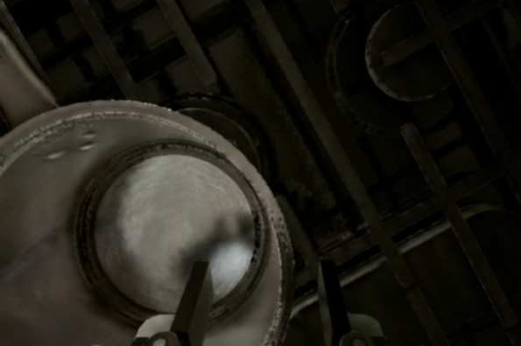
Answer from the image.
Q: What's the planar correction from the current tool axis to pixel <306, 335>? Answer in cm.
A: right 2.8; down 11.9
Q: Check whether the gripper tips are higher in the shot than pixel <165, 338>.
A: yep
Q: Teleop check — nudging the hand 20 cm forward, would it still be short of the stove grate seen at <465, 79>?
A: nope
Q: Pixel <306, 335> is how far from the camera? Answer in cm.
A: 25.5
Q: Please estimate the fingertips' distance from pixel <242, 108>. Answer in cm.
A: 16.1
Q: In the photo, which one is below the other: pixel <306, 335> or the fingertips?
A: pixel <306, 335>
